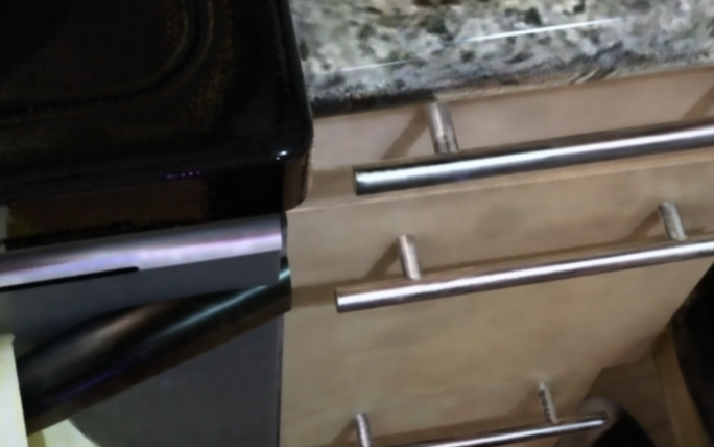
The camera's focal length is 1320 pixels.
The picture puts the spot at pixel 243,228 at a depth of 35.8 cm.
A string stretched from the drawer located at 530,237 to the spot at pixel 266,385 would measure 20.5 cm.
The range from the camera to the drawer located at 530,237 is 63.8 cm.
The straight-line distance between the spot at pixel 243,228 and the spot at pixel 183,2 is 6.2 cm.
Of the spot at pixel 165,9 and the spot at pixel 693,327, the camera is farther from the spot at pixel 693,327.
